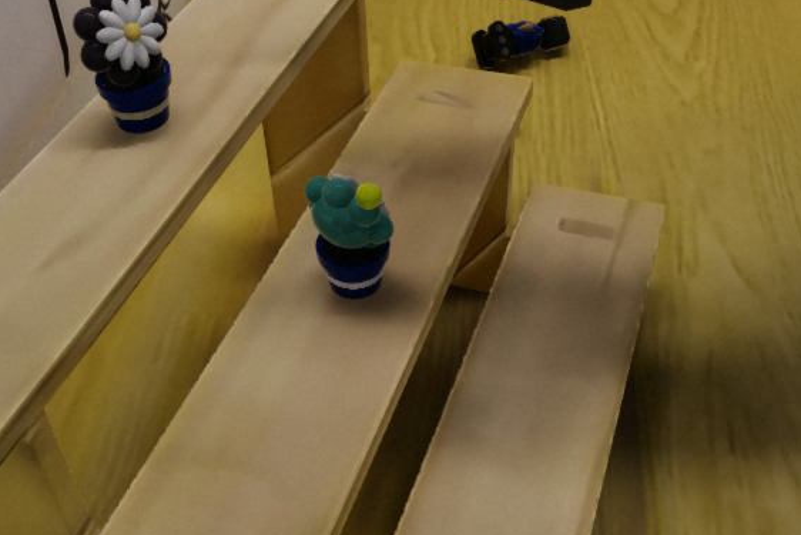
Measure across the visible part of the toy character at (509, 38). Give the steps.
True span ≈ 6.2 cm
Edge pixels: (474, 49), (567, 22)
Apparent span = √((567 − 474)² + (49 − 22)²) = 97 px
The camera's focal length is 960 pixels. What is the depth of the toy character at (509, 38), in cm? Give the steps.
Distance from the camera = focal length × true span / apparent span = 960 × 6.2 / 97 = 61.4 cm
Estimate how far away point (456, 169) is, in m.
0.377
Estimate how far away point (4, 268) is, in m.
0.269
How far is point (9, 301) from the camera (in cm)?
25.9
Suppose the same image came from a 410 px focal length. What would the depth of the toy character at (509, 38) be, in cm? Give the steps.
Distance from the camera = focal length × true span / apparent span = 410 × 6.2 / 97 = 26.2 cm
